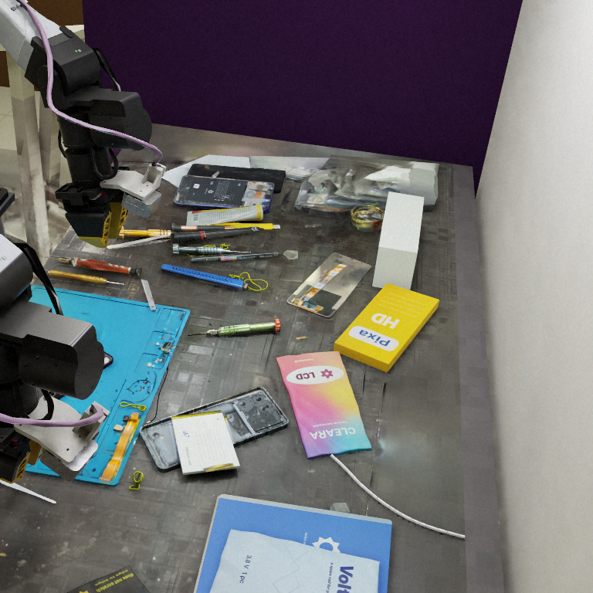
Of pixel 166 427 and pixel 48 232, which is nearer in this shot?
pixel 166 427

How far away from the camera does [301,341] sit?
3.897ft

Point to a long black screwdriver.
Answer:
[184,238]

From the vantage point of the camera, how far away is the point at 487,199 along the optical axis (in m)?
1.542

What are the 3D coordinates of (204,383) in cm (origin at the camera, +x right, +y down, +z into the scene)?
(-12.2, 11.5, 110.3)

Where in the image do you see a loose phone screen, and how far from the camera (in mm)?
(328, 286), 1294 mm

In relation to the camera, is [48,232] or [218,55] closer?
[218,55]

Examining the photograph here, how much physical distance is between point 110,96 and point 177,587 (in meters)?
0.612

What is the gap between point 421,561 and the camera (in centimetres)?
90.6

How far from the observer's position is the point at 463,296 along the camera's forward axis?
4.290ft

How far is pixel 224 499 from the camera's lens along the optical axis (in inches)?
36.95

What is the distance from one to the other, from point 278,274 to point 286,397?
0.277 meters

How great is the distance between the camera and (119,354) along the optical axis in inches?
44.58

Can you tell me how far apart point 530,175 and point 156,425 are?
2.024 ft

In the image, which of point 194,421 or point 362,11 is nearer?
point 194,421

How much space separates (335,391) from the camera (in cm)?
109.9

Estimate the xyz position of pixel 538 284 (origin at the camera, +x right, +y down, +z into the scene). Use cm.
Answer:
(29.6, -1.5, 102.5)

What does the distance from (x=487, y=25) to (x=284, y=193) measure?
47.2cm

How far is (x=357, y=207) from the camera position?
1461 millimetres

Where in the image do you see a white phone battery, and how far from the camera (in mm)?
(198, 454), 987 mm
